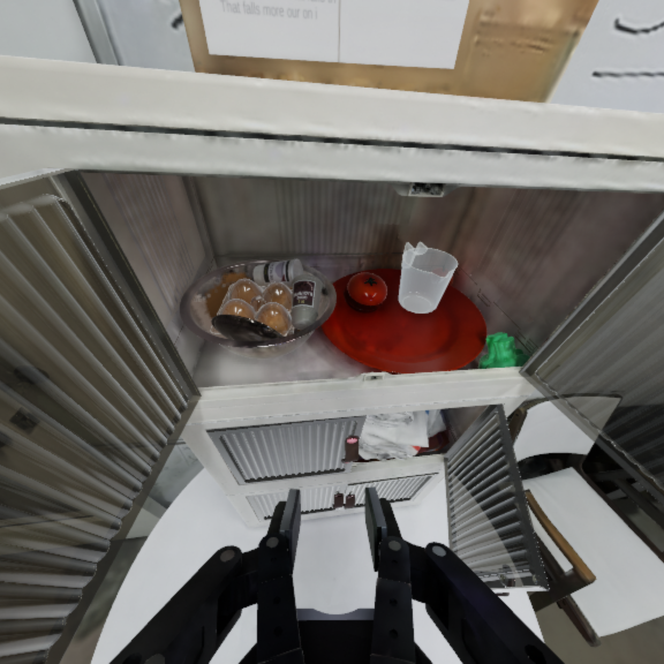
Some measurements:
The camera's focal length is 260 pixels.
Not the length, the width: how wide is the toy tomato (centimetres)? Reply in plain English. I'd say 6.7 cm.
Not the length, the width: how wide is the translucent measuring jug (centimetres)? Reply in plain English. I'd say 7.4 cm.
Sanity check: how long is the translucent measuring jug really (centimetres)? Reply in plain English. 11.0 cm end to end.
The translucent measuring jug is how far from the camera (centimetres)? Reply in plain English. Close to 42.7 cm.
From the camera's point of view, is the toy tomato or the toy pepper shaker near (303, 302) farther away? Reply in plain English. The more distant is the toy tomato.
